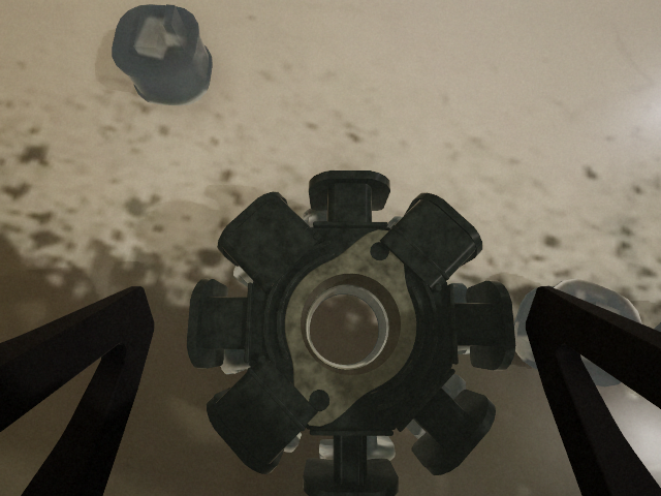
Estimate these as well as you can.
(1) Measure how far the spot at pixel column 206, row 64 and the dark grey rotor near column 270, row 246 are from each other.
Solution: About 10.6 centimetres
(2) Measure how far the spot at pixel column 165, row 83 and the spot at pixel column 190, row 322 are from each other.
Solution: About 10.3 centimetres
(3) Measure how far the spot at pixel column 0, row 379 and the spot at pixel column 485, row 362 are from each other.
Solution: About 10.1 centimetres
